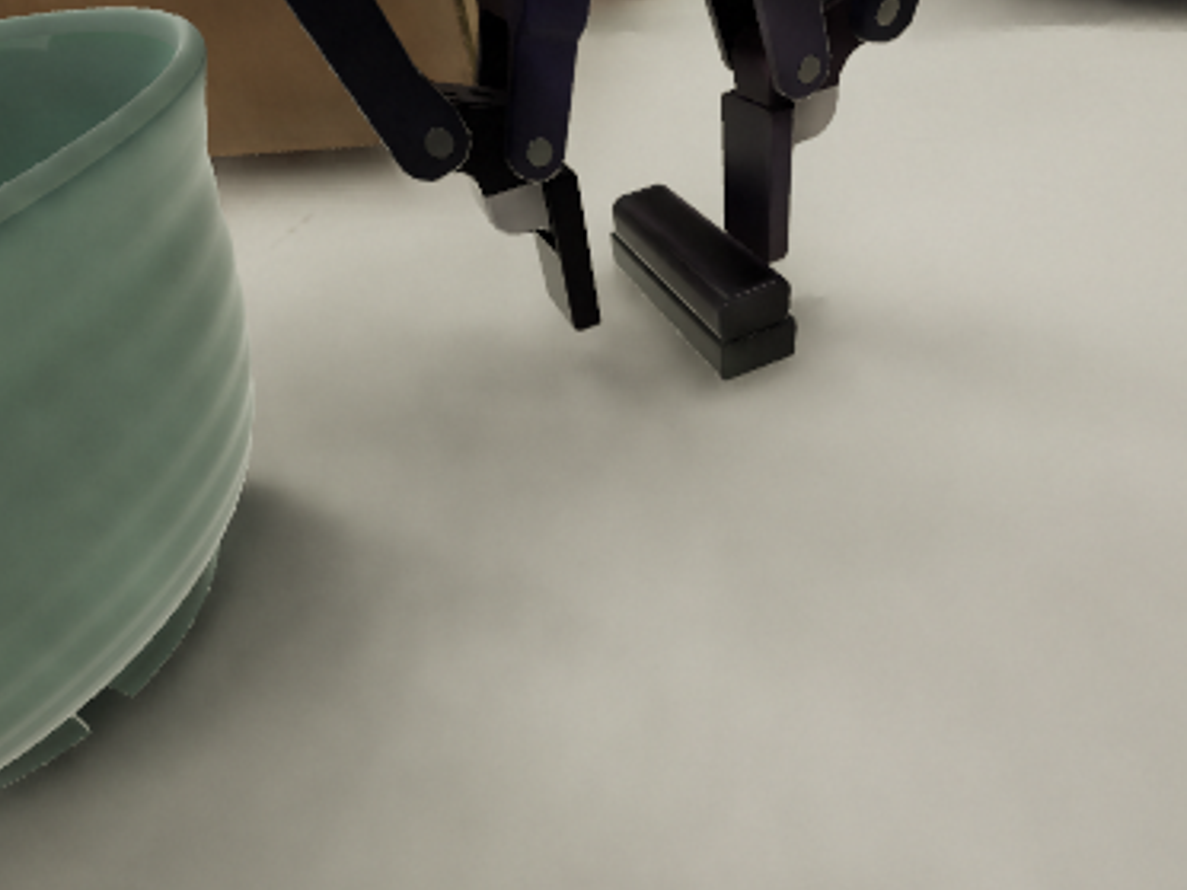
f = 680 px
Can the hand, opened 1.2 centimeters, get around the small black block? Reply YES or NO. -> NO
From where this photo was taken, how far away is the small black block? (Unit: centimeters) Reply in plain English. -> Its depth is about 17.1 centimeters.
